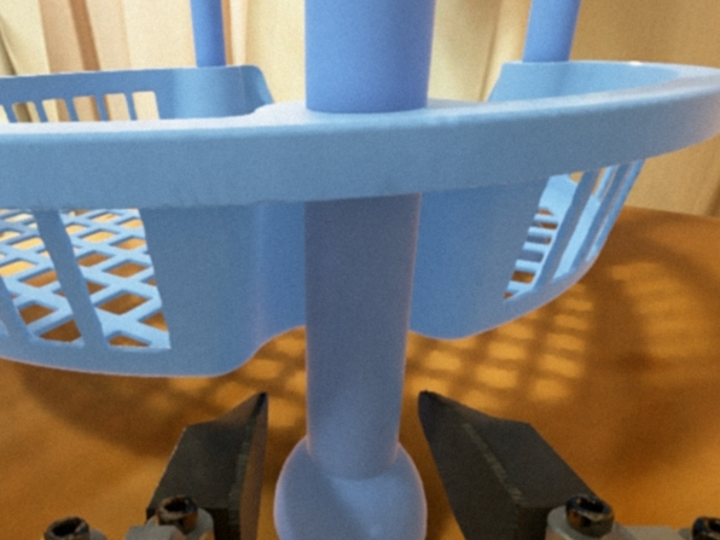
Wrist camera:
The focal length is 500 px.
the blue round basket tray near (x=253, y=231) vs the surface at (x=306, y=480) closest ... blue round basket tray near (x=253, y=231)
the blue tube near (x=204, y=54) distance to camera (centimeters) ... 33.7
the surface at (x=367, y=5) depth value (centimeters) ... 7.7
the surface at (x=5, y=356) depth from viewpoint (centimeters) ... 10.9
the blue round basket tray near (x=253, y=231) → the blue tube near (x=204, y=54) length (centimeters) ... 29.0
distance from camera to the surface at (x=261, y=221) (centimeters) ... 10.1
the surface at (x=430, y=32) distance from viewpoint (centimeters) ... 8.4
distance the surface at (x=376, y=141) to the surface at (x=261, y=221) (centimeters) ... 3.5
